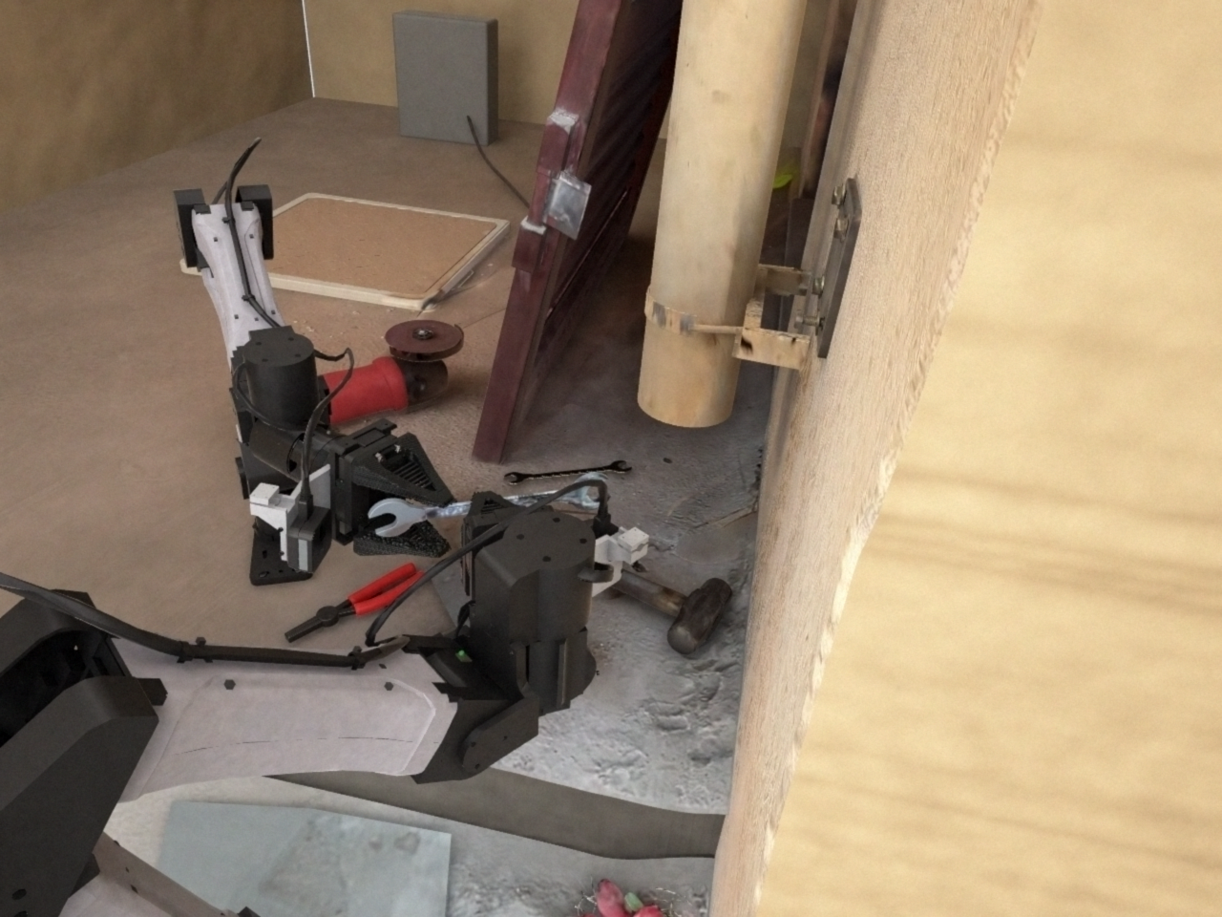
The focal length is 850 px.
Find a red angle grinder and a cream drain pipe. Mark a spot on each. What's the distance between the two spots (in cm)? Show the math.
Red angle grinder: pixel (412, 357), depth ≈ 127.3 cm
Cream drain pipe: pixel (746, 69), depth ≈ 72.4 cm
Difference across the image ≈ 44.8 cm
Depth difference = 127.3 - 72.4 = 54.9 cm
Distance = √(difference across the image² + depth difference²) = √(44.8² + 54.9²) = 70.9 cm
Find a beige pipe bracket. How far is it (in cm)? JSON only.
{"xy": [765, 345], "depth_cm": 80.6}
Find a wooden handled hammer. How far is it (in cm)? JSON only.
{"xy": [710, 607], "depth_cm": 95.9}
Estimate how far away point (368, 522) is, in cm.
74.2
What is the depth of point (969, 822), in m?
0.483
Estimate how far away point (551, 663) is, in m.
0.540
